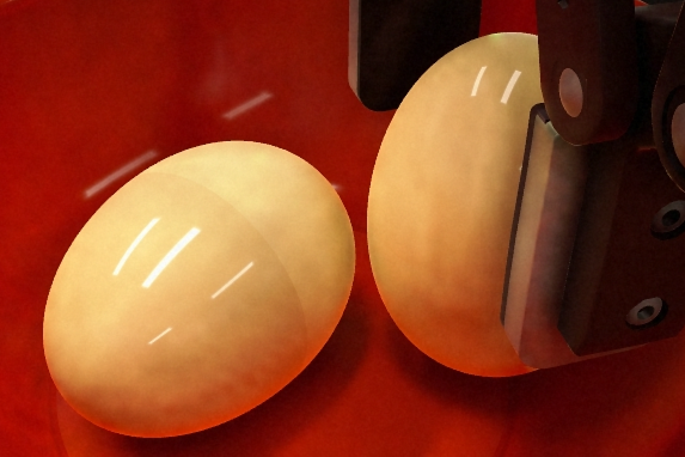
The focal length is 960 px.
- the egg near column 213, row 304 real width (centimetres): 6
